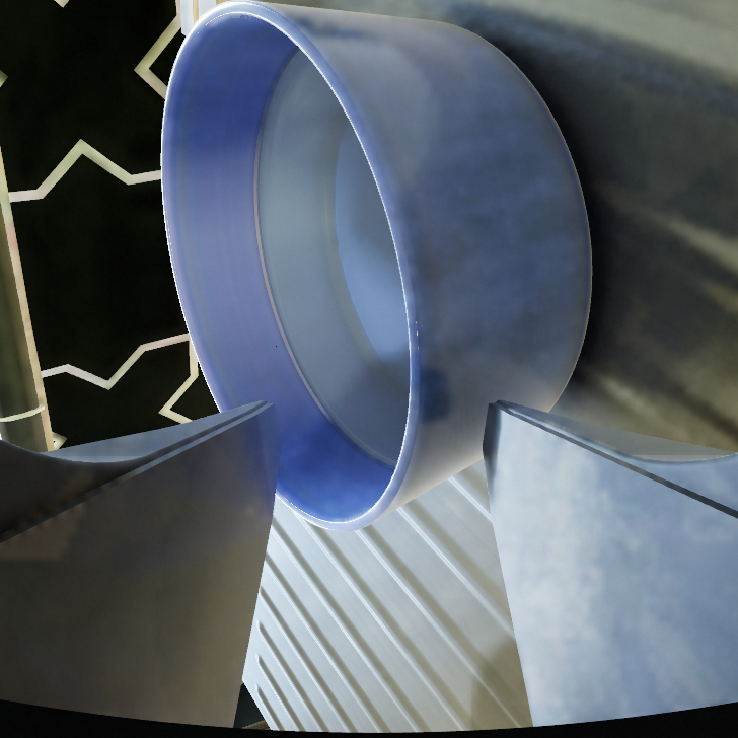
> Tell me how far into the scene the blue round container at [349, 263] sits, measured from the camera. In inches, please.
7.0 inches
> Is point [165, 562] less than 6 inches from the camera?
Yes
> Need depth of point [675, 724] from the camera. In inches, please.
0.6 inches
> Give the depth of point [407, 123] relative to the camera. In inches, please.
4.7 inches
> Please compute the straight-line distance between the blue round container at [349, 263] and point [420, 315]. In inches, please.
2.5 inches
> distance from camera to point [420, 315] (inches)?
4.6 inches
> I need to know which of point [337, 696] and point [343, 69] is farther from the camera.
Point [337, 696]
